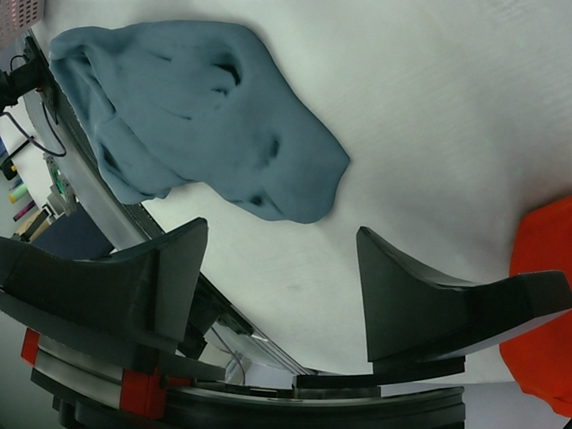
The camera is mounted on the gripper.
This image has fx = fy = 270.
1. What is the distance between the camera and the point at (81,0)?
roughly 18.1 cm
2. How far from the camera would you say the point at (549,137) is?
roughly 8.8 cm
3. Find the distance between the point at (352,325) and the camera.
roughly 29.5 cm
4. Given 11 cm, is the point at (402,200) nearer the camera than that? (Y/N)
N
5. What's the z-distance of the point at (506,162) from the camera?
roughly 11.2 cm
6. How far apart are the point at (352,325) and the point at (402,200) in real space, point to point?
roughly 19.2 cm
